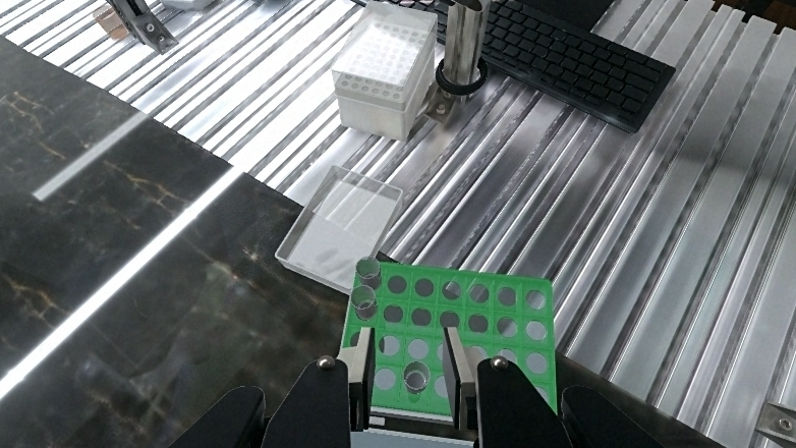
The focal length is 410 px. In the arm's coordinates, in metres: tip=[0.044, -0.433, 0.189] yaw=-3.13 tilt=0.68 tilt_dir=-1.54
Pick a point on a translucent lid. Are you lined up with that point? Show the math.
Translucent lid: pixel (333, 217)
Going straight down, the gripper lands at: (409, 389)
Error right in the image ~ -0.076 m
Error up in the image ~ 0.178 m
Image right, in the arm's axes = (cos(yaw), sin(yaw)) = (cos(-3.13), sin(-3.13)) = (-1.000, -0.012)
Image up, in the arm's axes = (-sin(yaw), cos(yaw)) = (0.012, -1.000)
Move = error right * image right + error up * image up = -0.076 * (-1.000, -0.012) + 0.178 * (0.012, -1.000) = (0.078, -0.177) m
New position = tip + move = (0.044, -0.433) + (0.078, -0.177) = (0.122, -0.610) m
Distance to move = sqrt(0.078**2 + (-0.177)**2) = 0.193 m
Lined up (within 0.02 m)? 0.193 >= 0.02, so no
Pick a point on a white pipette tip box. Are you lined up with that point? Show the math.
White pipette tip box: pixel (396, 63)
Going straight down, the gripper lands at: (409, 389)
Error right in the image ~ -0.008 m
Error up in the image ~ 0.307 m
Image right, in the arm's axes = (cos(yaw), sin(yaw)) = (cos(-3.13), sin(-3.13)) = (-1.000, -0.012)
Image up, in the arm's axes = (-sin(yaw), cos(yaw)) = (0.012, -1.000)
Move = error right * image right + error up * image up = -0.008 * (-1.000, -0.012) + 0.307 * (0.012, -1.000) = (0.012, -0.307) m
New position = tip + move = (0.044, -0.433) + (0.012, -0.307) = (0.056, -0.740) m
Distance to move = sqrt(0.012**2 + (-0.307)**2) = 0.307 m
Lined up (within 0.02 m)? 0.307 >= 0.02, so no
